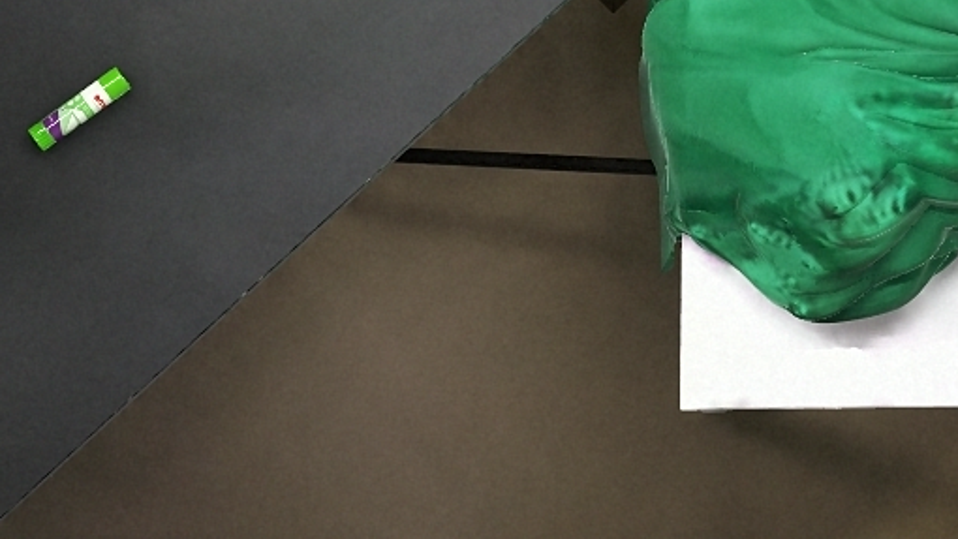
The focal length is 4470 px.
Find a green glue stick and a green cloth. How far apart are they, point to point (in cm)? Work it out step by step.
Green glue stick: pixel (59, 123), depth ~ 443.2 cm
Green cloth: pixel (786, 29), depth ~ 431.7 cm
Difference in the image plane ~ 72.3 cm
Depth difference = 443.2 - 431.7 = 11.5 cm
Total distance = sqrt(difference in the image plane**2 + depth difference**2) = sqrt(72.3**2 + 11.5**2) = 73.2 cm
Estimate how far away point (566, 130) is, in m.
5.16
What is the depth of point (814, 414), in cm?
511.1
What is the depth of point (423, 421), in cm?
511.6
